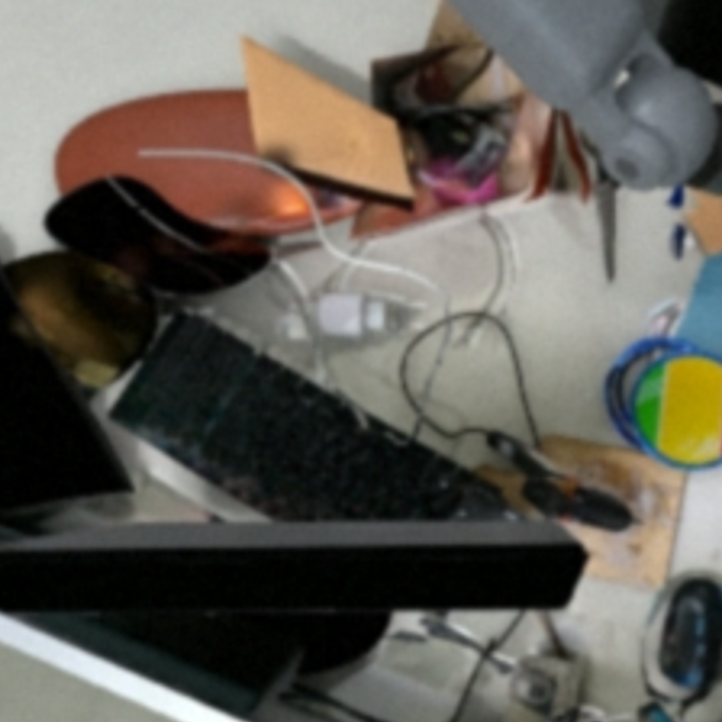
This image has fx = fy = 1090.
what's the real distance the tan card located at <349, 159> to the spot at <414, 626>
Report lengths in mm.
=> 424 mm.
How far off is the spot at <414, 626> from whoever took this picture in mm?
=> 983 mm.
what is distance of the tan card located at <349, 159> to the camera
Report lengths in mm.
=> 983 mm.
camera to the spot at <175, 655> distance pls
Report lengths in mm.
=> 859 mm.
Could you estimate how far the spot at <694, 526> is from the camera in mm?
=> 967 mm.
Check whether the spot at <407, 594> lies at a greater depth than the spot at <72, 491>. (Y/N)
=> N.
